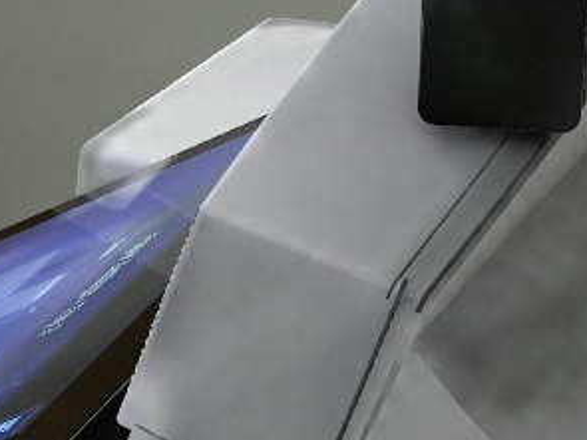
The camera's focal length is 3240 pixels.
camera to point x=450, y=54 distance pls Point x=450, y=54 sits about 418 mm away.
Distance from camera: which is greater, point x=504, y=377 or point x=201, y=94? Point x=201, y=94 is deeper.
What's the range from the camera to point x=396, y=327? 382 mm, roughly.
Not the pixel distance, the real one: how far is point x=331, y=108 from point x=504, y=377? Best guess: 46 mm.
